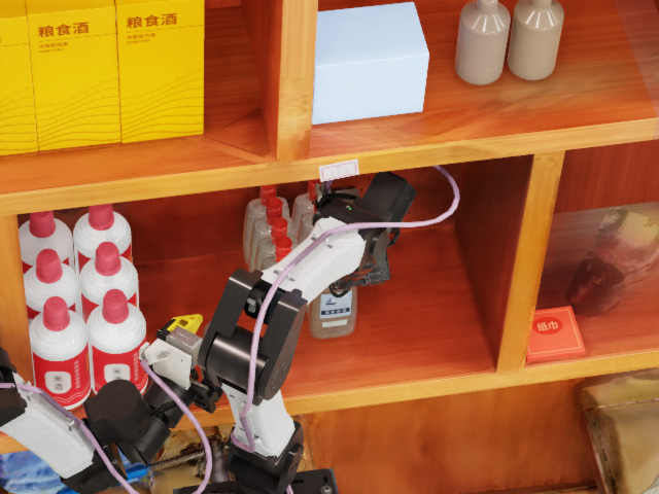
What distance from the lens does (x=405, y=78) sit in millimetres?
2656

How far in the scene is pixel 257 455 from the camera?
2790 millimetres

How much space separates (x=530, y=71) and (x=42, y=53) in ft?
1.966

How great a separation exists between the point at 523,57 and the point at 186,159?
0.423m

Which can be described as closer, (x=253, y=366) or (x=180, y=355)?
(x=253, y=366)

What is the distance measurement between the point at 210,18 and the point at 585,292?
71.7cm

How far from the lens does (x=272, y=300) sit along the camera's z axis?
101.56 inches

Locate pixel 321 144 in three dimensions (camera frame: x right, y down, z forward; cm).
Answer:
(-0.9, -12.0, 267.2)

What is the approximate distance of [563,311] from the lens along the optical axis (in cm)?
313.5

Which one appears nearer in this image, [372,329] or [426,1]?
[426,1]

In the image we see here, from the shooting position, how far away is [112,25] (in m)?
2.507

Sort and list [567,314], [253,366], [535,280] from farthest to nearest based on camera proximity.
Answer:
[567,314]
[535,280]
[253,366]

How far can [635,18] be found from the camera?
2825mm

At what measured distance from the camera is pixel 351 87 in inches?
104.37

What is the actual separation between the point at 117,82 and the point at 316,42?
0.237 meters

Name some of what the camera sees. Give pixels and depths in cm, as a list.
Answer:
- grey container (535, 62): 272.1 cm
- large yellow box (74, 100): 258.9 cm

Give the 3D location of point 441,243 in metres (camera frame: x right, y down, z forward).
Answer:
(0.158, -0.005, 3.215)

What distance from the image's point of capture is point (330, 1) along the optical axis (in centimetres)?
282.0
